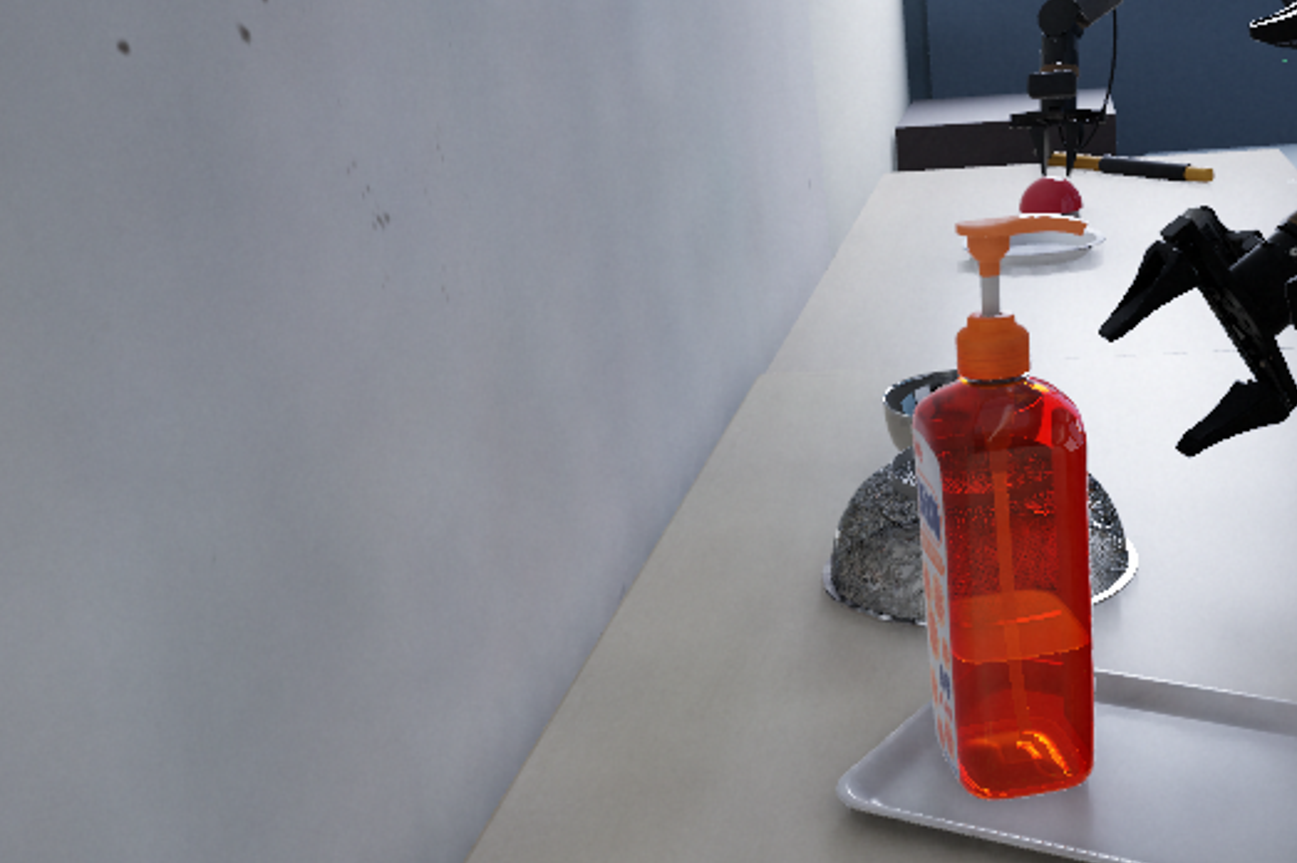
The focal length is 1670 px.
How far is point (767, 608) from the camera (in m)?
1.122
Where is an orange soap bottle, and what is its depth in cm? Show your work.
Position in the image: (1035, 507)
Opposite edges: (998, 218), (1007, 798)
Apparent span = sqrt((1007 - 998)^2 + (798 - 218)^2) = 580 px
Real span ≈ 28.6 cm
Distance from the camera = focal length * real span / apparent span = 1670 * 28.6 / 580 = 82.3 cm
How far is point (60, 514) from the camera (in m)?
0.519
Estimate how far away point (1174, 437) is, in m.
1.405
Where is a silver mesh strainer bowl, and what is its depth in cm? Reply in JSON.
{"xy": [884, 482], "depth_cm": 113.4}
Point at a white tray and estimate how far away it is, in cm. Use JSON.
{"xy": [1280, 774], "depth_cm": 85.8}
